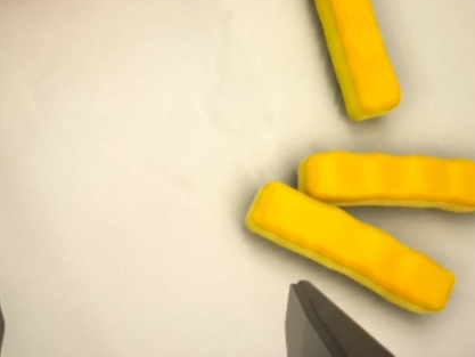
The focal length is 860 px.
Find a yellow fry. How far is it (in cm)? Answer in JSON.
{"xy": [347, 9], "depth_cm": 22.3}
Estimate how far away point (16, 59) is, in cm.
22.1
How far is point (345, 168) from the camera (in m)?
0.214
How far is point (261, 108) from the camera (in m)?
0.227
